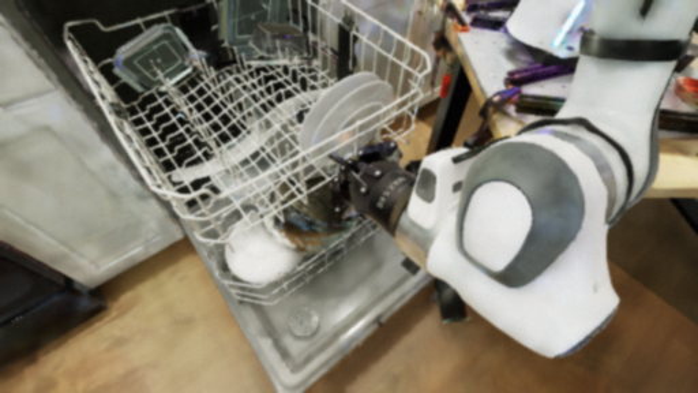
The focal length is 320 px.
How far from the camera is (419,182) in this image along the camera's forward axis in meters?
0.313

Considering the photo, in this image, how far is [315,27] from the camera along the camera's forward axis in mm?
919

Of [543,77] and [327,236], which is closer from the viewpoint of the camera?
[543,77]

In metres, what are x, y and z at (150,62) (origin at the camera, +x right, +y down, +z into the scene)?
(-0.442, -0.299, 0.707)

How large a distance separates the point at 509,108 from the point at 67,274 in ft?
3.875

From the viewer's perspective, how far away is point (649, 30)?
0.729 feet

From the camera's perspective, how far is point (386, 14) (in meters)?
1.014

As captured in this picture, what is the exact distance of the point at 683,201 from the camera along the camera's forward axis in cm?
123.2

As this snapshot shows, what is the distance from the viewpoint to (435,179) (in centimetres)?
29.7

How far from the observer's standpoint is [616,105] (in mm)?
256

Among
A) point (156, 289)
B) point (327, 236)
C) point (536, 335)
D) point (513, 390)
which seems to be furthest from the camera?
point (156, 289)

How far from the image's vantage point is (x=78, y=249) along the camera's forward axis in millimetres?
868

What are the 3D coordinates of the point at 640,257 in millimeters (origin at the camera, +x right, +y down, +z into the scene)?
(1091, 227, 1190)

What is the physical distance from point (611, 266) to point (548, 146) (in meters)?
1.300

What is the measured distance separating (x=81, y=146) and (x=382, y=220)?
0.727 metres

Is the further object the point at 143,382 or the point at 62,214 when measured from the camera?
the point at 143,382

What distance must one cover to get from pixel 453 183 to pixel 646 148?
0.150m
